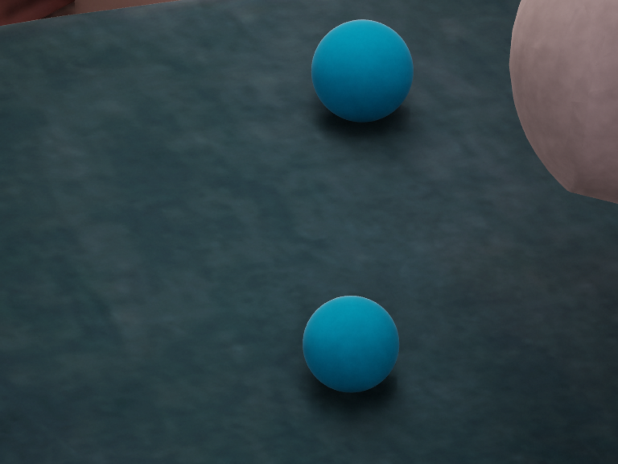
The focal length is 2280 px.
Can you measure the small blue ball located at 364,356 to the large blue ball located at 358,72? Answer in metres.
0.25
Depth-wise, the large blue ball located at 358,72 or the small blue ball located at 364,356: which comes first?
small blue ball
Give me the depth of the spot at pixel 603,86. Answer in metres.
0.75
Range to the spot at pixel 527,81? Answer in metres.
0.77
How far is it from the spot at pixel 76,5 over to the spot at pixel 603,86? Answer in metres.
2.21
